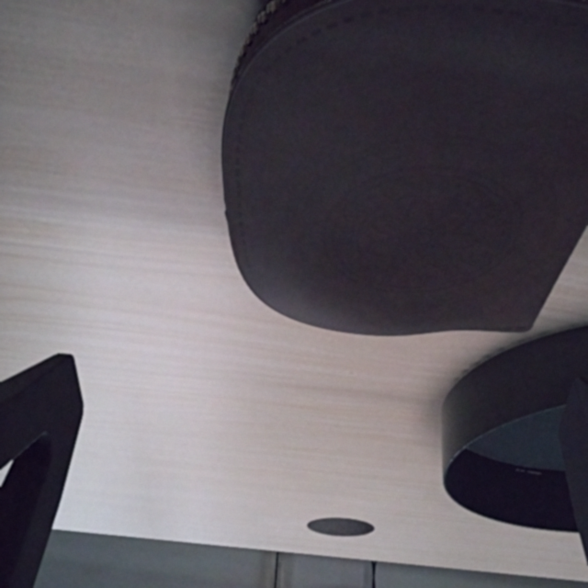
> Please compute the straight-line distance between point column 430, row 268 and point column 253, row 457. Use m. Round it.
0.22
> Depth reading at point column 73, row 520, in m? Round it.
0.49
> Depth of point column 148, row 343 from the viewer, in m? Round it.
0.26
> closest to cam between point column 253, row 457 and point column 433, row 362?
point column 433, row 362
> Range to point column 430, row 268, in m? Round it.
0.16
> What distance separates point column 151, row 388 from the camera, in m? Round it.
0.29
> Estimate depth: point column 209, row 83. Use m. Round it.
0.15
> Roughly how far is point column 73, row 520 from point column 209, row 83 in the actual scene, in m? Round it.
0.43
